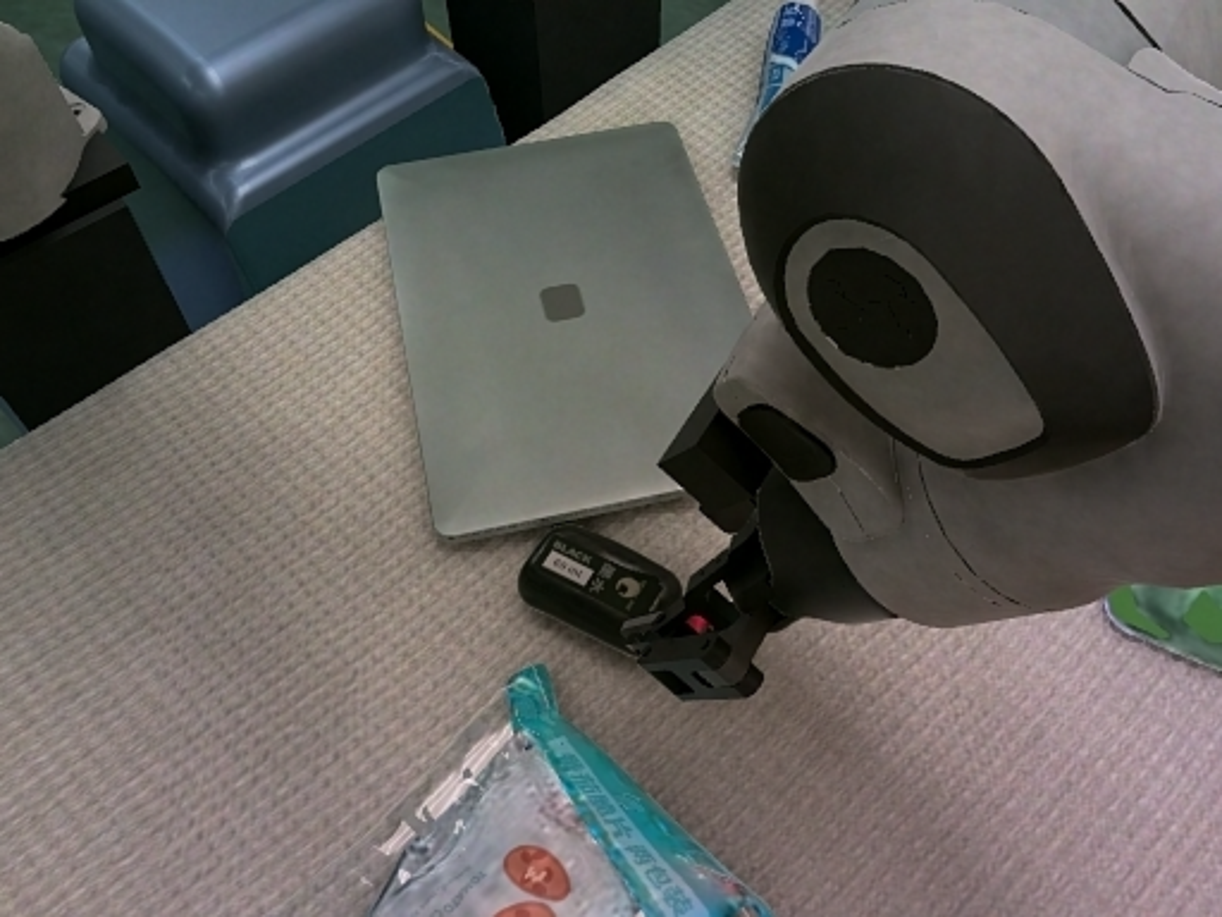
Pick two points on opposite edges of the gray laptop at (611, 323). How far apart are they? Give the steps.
Real size ≈ 21.2 cm
Edges: (406, 357), (746, 301)
Size in the image = √((746 − 406)² + (357 − 301)²) = 345 px
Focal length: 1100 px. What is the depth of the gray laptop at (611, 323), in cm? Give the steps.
Distance = focal length × real size / size in the image = 1100 × 21.2 / 345 = 67.6 cm
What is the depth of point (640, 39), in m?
1.006
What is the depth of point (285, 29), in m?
0.826
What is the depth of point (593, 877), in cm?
45.1
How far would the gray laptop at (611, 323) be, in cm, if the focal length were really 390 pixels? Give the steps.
Distance = focal length × real size / size in the image = 390 × 21.2 / 345 = 24.0 cm
